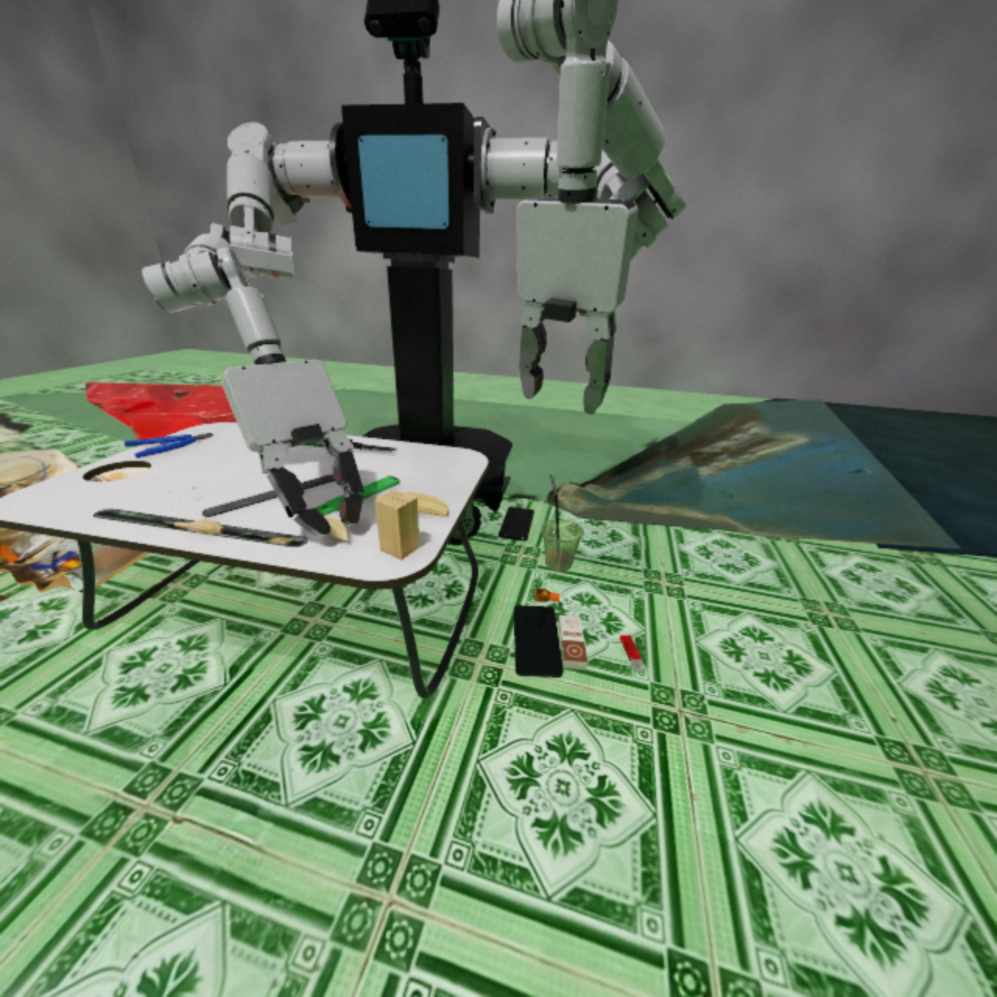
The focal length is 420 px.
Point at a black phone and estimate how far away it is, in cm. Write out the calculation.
Location: (546, 648)
Edge pixels: (514, 641), (559, 641)
Size in pixels = 559 - 514 = 45 px
Physical size ~ 10.8 cm
Distance = focal length * physical size / size in pixels = 420 * 10.8 / 45 = 100.8 cm
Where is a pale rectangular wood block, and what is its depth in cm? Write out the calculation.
Location: (394, 535)
Edge pixels: (394, 489), (402, 559)
Size in pixels = sqrt((402 - 394)**2 + (559 - 489)**2) = 70 px
Physical size ~ 11.3 cm
Distance = focal length * physical size / size in pixels = 420 * 11.3 / 70 = 67.8 cm
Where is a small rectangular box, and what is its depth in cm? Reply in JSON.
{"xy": [569, 634], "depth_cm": 100.6}
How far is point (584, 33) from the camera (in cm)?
43.2
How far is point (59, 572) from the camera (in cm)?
109.6
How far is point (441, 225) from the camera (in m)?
1.000
